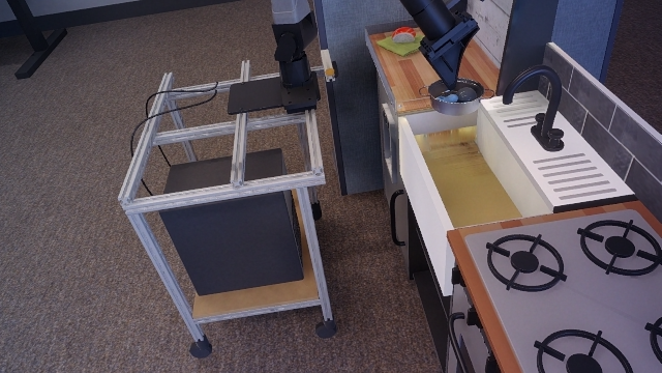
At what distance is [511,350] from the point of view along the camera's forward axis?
20.68 inches

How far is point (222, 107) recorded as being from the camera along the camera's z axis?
2.110 meters

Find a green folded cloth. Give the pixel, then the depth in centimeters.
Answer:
[412,48], 111.9 centimeters

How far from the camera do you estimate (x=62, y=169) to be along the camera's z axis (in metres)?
1.878

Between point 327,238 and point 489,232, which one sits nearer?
point 489,232

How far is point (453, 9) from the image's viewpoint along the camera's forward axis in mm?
1151

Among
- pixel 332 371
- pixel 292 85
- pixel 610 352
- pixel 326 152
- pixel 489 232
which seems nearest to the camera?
pixel 610 352

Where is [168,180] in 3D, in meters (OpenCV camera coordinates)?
(-0.341, -0.012, 0.991)

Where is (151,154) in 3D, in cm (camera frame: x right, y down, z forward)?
(-71.3, -12.5, 188.2)

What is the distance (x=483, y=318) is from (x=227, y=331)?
816 mm

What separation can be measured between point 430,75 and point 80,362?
110.0cm

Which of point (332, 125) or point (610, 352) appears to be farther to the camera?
point (332, 125)

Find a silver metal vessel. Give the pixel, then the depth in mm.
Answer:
(441, 107), 829 mm

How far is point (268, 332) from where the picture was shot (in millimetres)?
1193

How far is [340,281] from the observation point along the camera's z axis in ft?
4.228

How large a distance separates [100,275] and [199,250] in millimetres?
603

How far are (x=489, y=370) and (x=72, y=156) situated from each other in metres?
1.886

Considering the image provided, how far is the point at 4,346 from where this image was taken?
125.5 cm

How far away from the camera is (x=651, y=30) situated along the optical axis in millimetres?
2186
